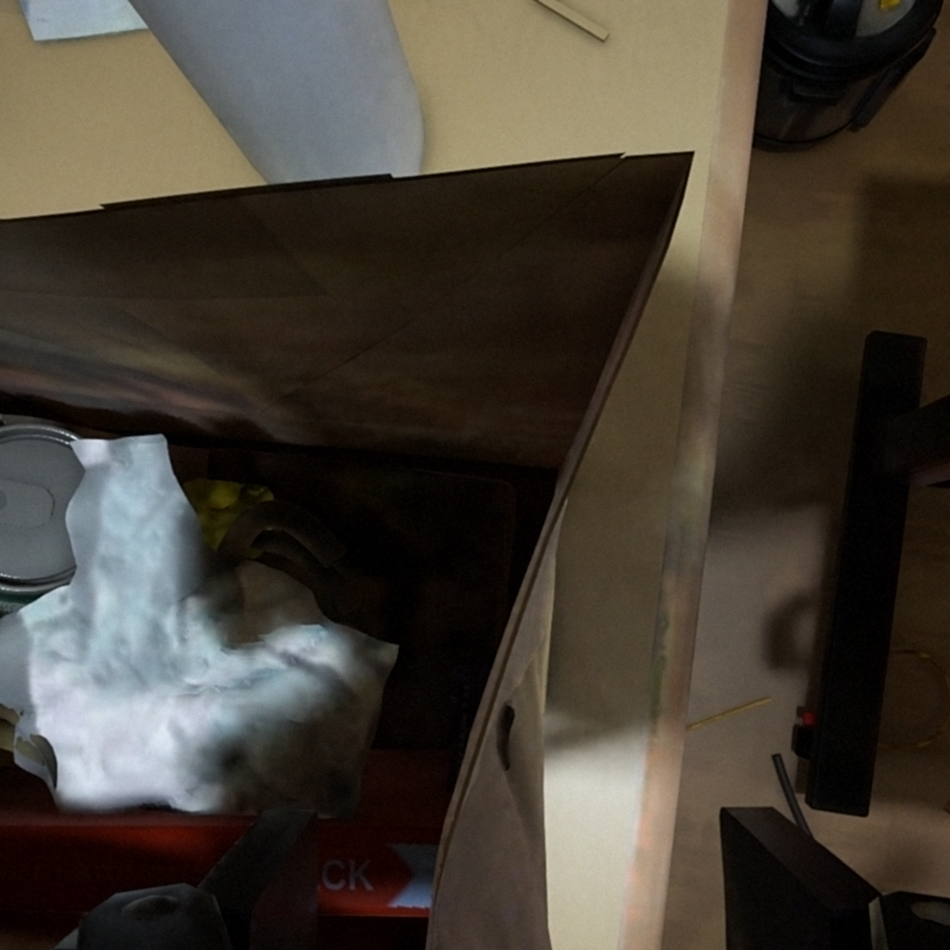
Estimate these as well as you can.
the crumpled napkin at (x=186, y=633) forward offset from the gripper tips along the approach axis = 13.2 cm.
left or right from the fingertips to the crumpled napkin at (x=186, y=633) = Left.
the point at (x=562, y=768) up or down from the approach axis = Down.
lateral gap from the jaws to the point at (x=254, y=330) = 5.8 cm left.
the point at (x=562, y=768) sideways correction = 4.3 cm right.
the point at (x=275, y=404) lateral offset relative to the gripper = 9.0 cm left.
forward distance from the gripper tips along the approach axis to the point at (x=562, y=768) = 35.0 cm.
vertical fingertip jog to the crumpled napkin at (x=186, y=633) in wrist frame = 2.4 cm up.
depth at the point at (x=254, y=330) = 19.0 cm.
